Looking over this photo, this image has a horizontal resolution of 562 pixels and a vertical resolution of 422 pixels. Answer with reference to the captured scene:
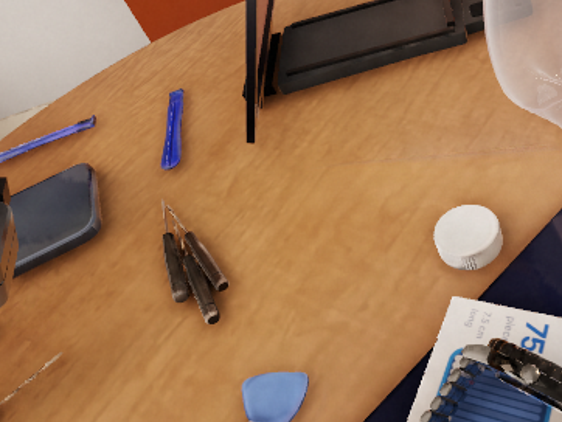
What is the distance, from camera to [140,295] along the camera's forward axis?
37.1 centimetres

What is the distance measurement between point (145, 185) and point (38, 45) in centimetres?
169.2

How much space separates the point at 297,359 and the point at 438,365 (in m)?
0.078

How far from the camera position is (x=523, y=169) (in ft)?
1.057

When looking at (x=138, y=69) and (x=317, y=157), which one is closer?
(x=317, y=157)

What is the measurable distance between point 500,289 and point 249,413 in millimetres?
117

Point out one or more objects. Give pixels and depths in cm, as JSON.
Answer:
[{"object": "screen magnifier", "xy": [365, 38], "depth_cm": 43.5}, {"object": "white bottle cap", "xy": [464, 225], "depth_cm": 30.1}]

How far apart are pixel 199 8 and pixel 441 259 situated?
1614 mm

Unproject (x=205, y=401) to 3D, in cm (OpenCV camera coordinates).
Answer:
(-3.1, 8.2, 31.1)

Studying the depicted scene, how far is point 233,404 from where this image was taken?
30.4 cm

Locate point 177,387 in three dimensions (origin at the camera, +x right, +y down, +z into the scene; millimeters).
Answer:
(-44, 78, 322)

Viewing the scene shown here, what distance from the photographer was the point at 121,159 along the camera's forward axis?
0.464 meters

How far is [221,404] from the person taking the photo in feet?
1.006

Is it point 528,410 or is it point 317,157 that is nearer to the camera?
point 528,410

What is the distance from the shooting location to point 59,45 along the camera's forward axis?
196.7 cm

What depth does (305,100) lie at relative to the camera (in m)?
0.431

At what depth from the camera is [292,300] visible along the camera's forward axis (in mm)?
328
